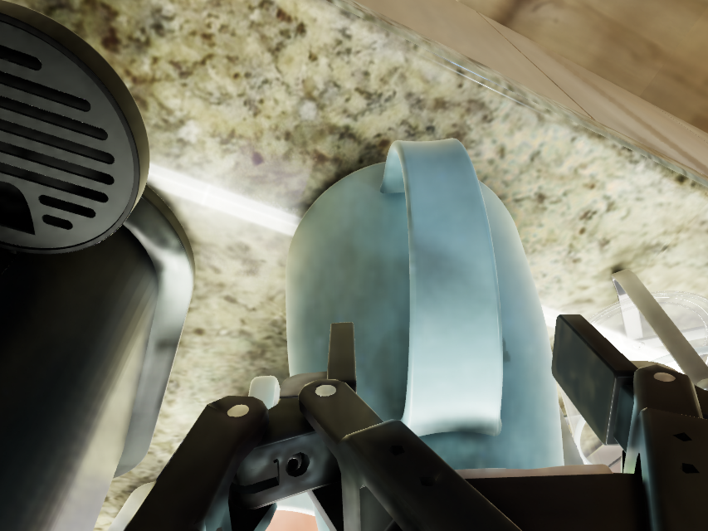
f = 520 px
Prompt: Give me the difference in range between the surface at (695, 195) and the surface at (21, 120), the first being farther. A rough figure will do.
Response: 4 inches

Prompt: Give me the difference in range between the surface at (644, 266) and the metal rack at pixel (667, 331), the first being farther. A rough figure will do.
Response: 2 inches

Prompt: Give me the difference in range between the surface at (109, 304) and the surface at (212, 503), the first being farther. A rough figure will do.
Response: 6 inches

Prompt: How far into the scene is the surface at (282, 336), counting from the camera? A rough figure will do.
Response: 13 inches

